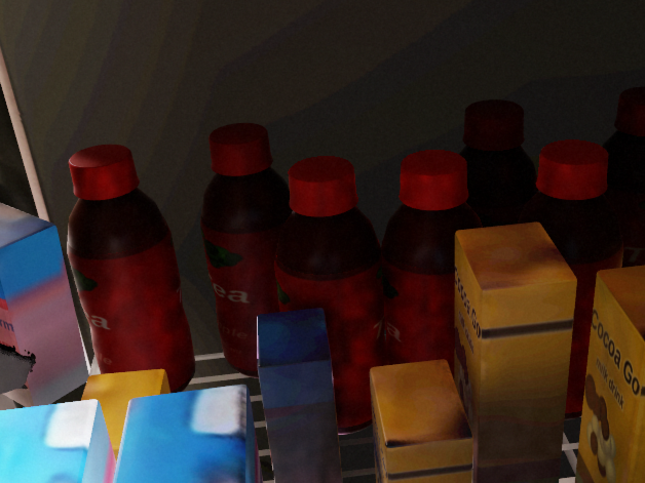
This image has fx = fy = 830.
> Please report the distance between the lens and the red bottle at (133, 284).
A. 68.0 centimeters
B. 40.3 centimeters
B.
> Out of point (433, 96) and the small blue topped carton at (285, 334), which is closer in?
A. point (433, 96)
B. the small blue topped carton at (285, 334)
B.
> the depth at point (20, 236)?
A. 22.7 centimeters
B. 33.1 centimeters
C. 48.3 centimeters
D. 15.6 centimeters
B.
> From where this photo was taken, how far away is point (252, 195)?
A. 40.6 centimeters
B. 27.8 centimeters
A.
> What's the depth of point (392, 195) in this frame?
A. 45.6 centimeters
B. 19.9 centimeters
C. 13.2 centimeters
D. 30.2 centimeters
A.
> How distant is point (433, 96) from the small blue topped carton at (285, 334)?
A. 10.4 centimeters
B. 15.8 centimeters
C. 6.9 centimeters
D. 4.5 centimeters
B.
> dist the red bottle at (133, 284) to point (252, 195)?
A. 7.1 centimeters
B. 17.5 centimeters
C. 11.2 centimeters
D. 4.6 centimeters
A.
